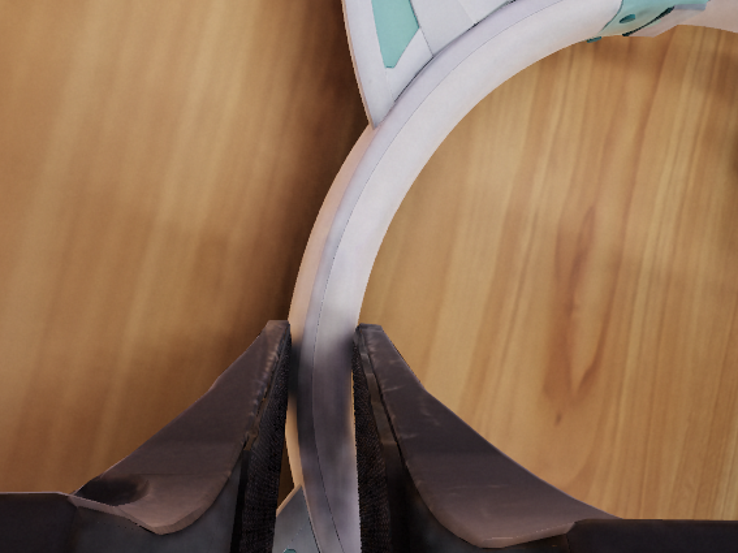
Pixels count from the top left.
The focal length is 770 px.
Tell me the distance between the camera and the spot at x=448, y=532. I need it in metres. Number only.
0.061

What's the distance from my viewpoint to the spot at x=271, y=197 in metres? Number only.
0.166

Let me know the depth of the spot at x=151, y=311. I need it in metres. Number only.
0.157

From this vantage point, how far off is the spot at x=149, y=349 in metres? Number only.
0.157

Which is farther from the spot the photo was taken from, the spot at x=363, y=362 or the spot at x=378, y=284?
spot at x=378, y=284

Could you work out the distance between the spot at x=378, y=284 and the spot at x=151, y=311 in metres? Number only.
0.051

The spot at x=149, y=349 to the spot at x=112, y=280, how far in metres? Number only.
0.016

camera to the spot at x=112, y=280 distance pls
I need it in metres. Number only.
0.154

